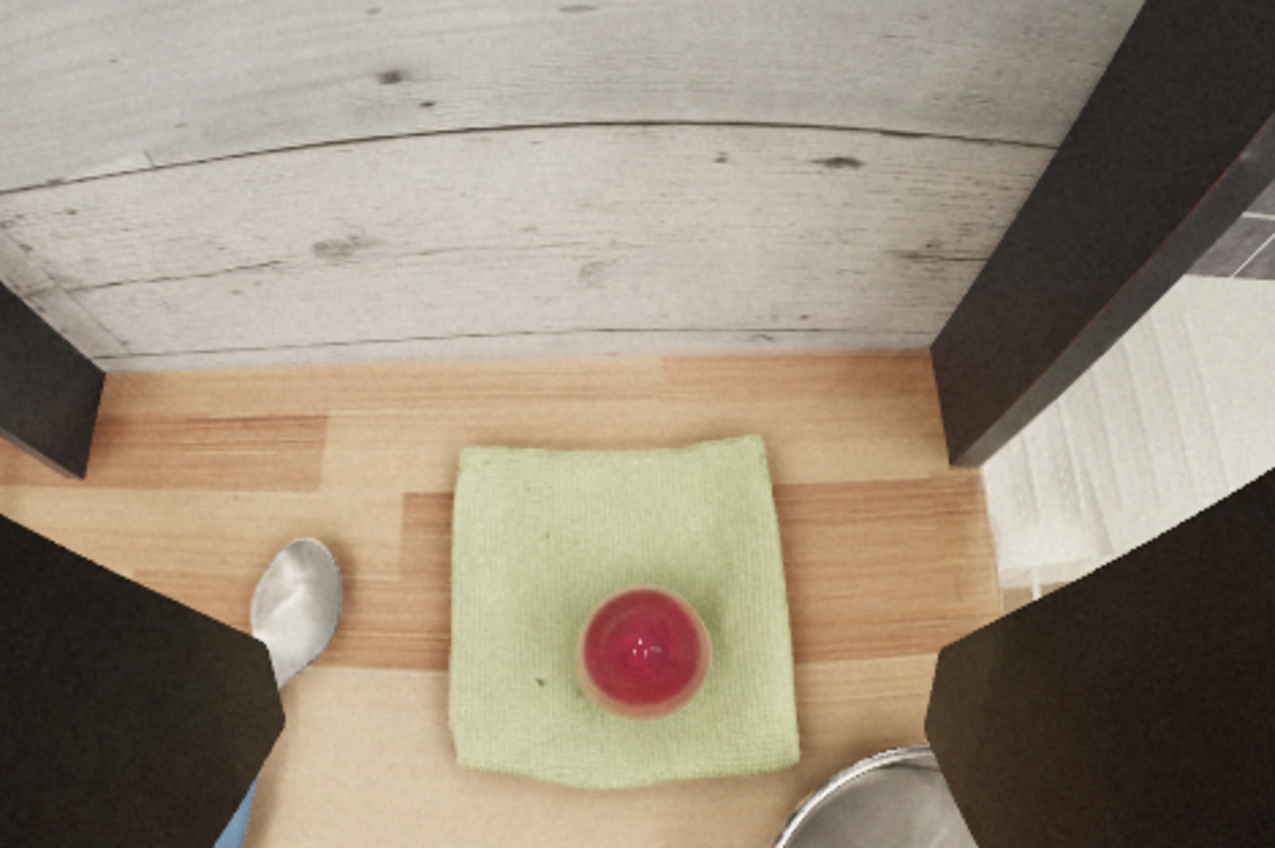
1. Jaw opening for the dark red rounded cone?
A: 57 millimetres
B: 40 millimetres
B
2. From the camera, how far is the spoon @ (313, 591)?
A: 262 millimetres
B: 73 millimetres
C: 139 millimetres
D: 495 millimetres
A
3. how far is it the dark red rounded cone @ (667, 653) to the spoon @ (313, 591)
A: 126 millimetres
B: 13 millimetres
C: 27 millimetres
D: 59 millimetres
A
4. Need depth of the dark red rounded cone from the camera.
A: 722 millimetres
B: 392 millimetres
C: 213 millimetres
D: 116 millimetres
C
